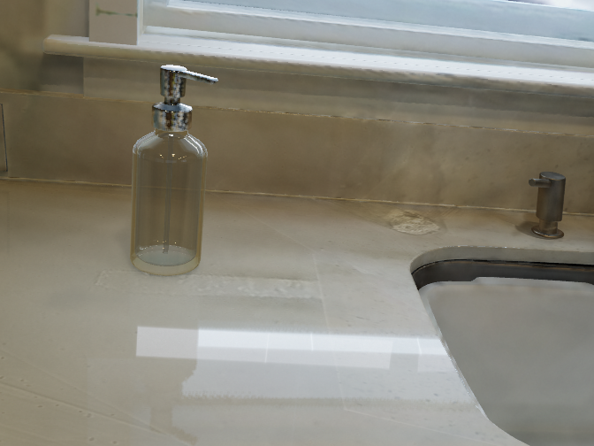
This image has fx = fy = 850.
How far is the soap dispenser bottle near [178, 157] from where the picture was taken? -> Approx. 76.7 cm
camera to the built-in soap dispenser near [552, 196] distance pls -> Approx. 98.9 cm
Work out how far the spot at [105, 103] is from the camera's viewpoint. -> Approx. 99.2 cm
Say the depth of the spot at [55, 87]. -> Approx. 99.8 cm
